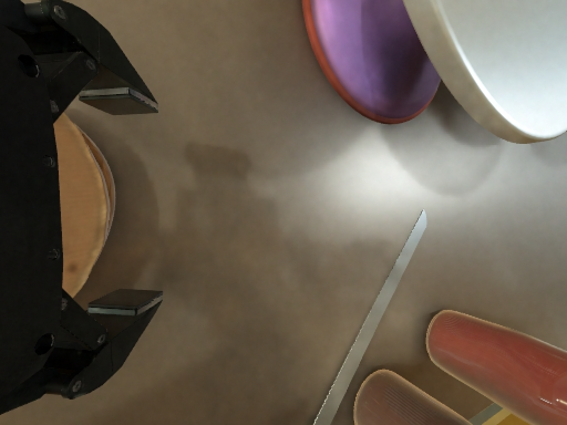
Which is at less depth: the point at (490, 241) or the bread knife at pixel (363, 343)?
The bread knife at pixel (363, 343)
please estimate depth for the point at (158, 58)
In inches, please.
7.4 inches
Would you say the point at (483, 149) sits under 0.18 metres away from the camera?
No
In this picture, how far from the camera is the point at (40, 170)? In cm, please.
6.5 centimetres
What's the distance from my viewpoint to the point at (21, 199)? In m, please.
0.061 metres
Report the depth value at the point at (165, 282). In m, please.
0.194 metres
